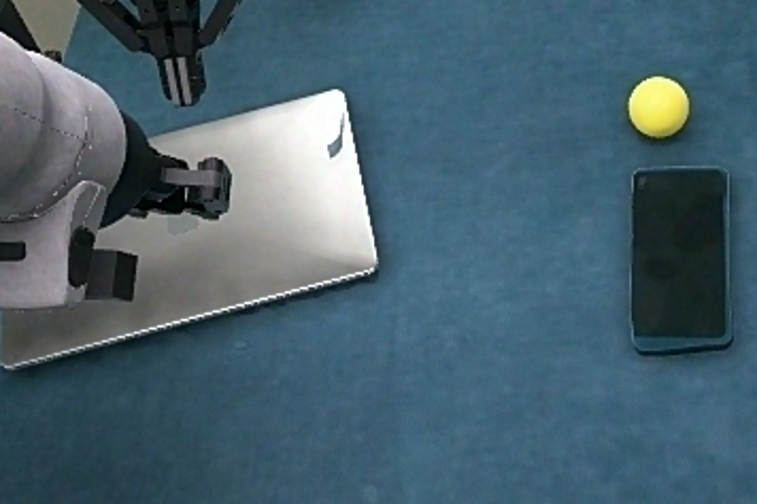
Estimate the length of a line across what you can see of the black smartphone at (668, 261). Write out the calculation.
Physical size ≈ 7.7 cm
Edge pixels: (629, 261), (728, 261)
Size in pixels = 728 − 629 = 99 px
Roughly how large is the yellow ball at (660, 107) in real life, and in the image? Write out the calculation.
Physical size ≈ 5.0 cm
Edge pixels: (631, 93), (684, 120)
Size in pixels = √((684 − 631)² + (120 − 93)²) = 59 px
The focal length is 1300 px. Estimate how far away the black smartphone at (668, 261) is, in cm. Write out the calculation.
Distance = focal length × physical size / size in pixels = 1300 × 7.7 / 99 = 101.1 cm
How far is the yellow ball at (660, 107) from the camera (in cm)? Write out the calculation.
Distance = focal length × physical size / size in pixels = 1300 × 5.0 / 59 = 110.2 cm
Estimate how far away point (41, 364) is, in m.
1.034
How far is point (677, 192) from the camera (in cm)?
107.1
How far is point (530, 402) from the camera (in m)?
0.969
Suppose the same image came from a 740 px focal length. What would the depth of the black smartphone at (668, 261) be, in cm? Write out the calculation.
Distance = focal length × physical size / size in pixels = 740 × 7.7 / 99 = 57.6 cm
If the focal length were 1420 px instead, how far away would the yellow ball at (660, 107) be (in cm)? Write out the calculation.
Distance = focal length × physical size / size in pixels = 1420 × 5.0 / 59 = 120.3 cm
